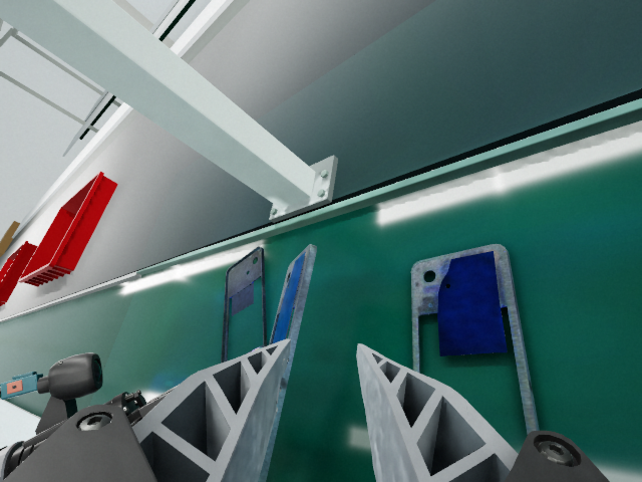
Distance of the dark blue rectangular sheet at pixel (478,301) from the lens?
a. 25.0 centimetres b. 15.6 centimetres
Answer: a
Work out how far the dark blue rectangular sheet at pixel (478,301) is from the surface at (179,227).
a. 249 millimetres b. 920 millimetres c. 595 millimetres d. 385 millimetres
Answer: c
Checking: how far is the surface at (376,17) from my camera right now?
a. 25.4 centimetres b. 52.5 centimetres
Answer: b
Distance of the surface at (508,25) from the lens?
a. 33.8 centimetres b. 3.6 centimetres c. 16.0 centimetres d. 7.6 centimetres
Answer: a
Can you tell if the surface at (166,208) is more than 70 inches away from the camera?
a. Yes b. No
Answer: b
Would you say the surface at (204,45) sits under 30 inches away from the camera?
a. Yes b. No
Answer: b
